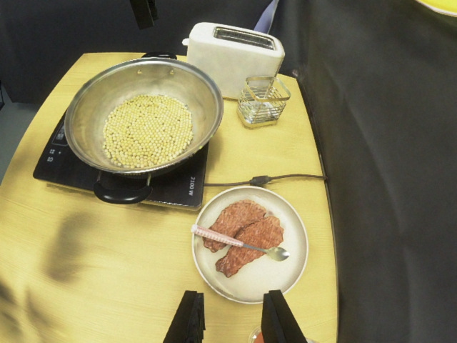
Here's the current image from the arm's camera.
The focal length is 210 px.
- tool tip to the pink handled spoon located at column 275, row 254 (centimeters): 28.1
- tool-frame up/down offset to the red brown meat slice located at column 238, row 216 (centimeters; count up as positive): 0.2
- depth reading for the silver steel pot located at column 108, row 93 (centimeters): 36.7
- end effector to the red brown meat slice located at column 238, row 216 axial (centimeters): 27.4
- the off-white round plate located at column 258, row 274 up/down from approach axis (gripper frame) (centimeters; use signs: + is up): -9.9
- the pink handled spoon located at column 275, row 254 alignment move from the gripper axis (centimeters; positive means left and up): (-8.5, -7.1)
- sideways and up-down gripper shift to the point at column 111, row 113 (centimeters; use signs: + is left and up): (24.6, 20.4)
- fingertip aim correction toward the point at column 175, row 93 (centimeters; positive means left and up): (12.0, 25.5)
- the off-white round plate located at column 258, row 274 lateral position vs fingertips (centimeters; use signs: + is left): -5.0
